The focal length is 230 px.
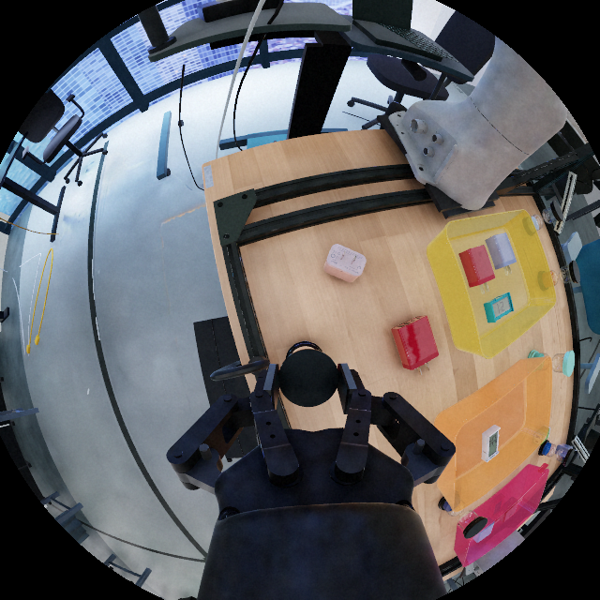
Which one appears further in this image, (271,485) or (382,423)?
(382,423)

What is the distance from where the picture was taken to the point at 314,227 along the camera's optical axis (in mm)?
297

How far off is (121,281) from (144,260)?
21.7 cm

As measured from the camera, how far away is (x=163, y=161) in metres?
1.061

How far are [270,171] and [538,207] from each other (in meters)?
0.671

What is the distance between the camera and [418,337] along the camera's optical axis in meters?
0.248

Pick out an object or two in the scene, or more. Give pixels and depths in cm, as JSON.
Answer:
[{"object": "lavender plug adapter", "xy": [502, 252], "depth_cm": 26.6}, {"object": "red plug adapter", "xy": [418, 346], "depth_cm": 24.7}, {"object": "orange tray", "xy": [520, 427], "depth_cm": 25.0}, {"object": "hourglass", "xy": [310, 376], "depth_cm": 16.2}]

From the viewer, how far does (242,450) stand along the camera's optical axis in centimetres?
53.7

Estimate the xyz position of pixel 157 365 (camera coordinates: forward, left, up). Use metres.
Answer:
(1.010, 0.757, -0.347)

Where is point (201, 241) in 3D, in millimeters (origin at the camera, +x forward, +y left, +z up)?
(1089, 520, 308)

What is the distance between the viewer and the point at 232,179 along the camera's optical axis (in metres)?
0.308

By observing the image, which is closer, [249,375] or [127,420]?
[249,375]

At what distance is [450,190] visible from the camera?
0.831 feet

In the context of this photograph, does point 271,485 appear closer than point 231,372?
Yes

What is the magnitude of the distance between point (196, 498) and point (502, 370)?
5.264ft

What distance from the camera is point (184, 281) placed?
1.063m

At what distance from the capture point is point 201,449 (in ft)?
0.264

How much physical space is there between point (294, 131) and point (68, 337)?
190.6 cm
